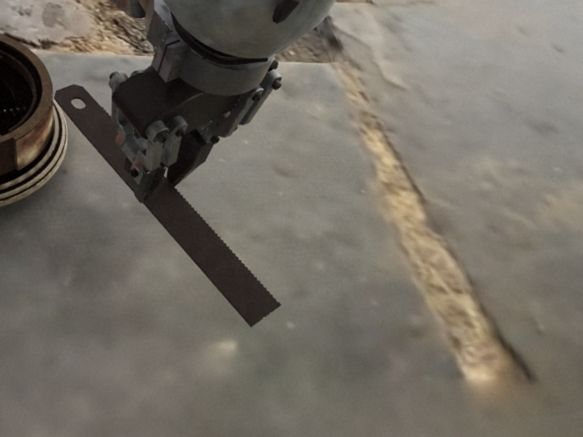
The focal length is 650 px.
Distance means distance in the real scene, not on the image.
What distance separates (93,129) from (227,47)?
0.669 feet

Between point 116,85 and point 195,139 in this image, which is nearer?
point 116,85

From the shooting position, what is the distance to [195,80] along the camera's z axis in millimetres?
292

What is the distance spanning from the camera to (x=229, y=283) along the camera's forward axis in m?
0.397

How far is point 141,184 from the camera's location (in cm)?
37.6

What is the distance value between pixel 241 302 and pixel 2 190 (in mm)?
213

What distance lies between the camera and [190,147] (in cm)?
38.9

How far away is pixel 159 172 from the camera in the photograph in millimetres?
370

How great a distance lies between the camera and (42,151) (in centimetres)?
50.4

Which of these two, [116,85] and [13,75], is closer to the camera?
[116,85]

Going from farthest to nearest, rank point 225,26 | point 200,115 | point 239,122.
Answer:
point 239,122 → point 200,115 → point 225,26

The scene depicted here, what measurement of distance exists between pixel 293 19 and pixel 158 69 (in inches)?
2.92

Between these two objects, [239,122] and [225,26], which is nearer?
[225,26]

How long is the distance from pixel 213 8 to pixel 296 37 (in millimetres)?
38

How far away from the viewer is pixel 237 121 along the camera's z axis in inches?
14.21

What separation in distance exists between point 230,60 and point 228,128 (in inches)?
3.46

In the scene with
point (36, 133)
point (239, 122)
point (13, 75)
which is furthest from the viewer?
point (13, 75)

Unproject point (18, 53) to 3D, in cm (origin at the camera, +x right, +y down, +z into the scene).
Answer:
(-21.3, -12.9, 49.8)

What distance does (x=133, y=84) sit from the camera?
0.301 metres

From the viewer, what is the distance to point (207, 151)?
1.295 ft

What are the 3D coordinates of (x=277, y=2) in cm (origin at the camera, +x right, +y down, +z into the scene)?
(-0.5, -7.9, 23.7)

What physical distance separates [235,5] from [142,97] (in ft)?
0.268

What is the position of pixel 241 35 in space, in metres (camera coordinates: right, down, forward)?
(-0.020, -0.071, 0.252)
